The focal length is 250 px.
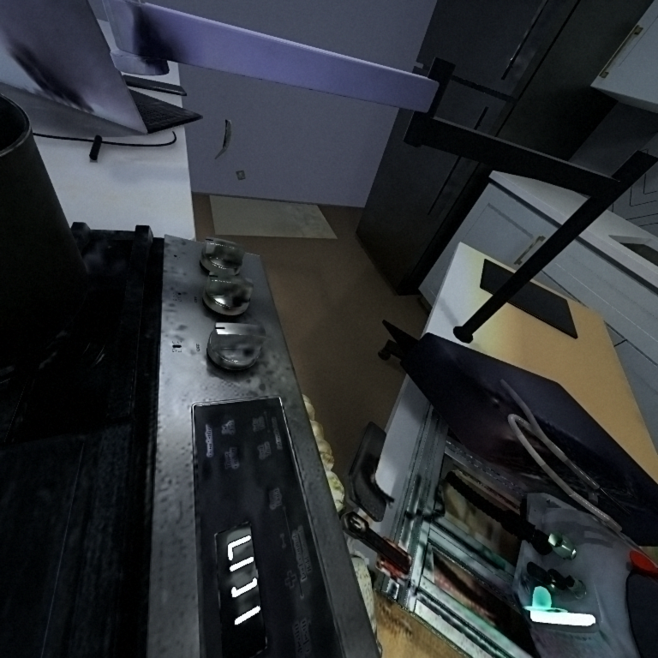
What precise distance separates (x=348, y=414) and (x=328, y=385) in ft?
0.575

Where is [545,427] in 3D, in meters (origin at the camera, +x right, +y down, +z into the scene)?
(0.315, 0.144, 0.369)

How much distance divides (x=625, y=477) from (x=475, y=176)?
4.754 ft

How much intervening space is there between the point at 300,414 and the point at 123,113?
71.1 cm

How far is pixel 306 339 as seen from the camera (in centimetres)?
146.6

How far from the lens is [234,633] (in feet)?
0.492

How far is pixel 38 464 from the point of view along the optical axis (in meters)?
0.161

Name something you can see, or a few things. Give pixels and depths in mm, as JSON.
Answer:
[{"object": "flat black rectangular panel", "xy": [552, 310], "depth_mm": 886}, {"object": "black stovetop", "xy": [126, 386], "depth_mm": 195}, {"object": "range knob", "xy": [231, 256], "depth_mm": 338}]

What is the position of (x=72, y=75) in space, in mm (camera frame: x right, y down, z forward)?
(-489, -482, 483)

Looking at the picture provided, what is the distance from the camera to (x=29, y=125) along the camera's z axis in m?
0.152

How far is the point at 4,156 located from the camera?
0.427ft

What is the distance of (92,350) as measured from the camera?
0.253 metres

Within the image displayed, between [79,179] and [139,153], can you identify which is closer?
[79,179]

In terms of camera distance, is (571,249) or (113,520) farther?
(571,249)

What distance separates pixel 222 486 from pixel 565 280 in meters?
1.430

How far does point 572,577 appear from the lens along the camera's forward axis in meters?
0.290

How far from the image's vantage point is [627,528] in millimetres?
376

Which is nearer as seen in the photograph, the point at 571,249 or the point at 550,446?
the point at 550,446
